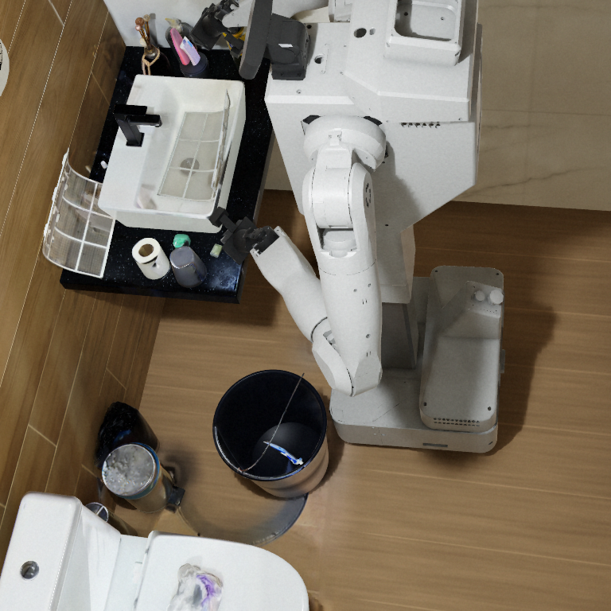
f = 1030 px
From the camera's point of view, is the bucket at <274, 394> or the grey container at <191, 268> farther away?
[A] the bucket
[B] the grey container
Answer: [A] the bucket
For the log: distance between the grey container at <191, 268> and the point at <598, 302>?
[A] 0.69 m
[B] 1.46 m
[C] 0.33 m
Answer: [B] 1.46 m
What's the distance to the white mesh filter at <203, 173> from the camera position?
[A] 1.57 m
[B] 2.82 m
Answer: [B] 2.82 m
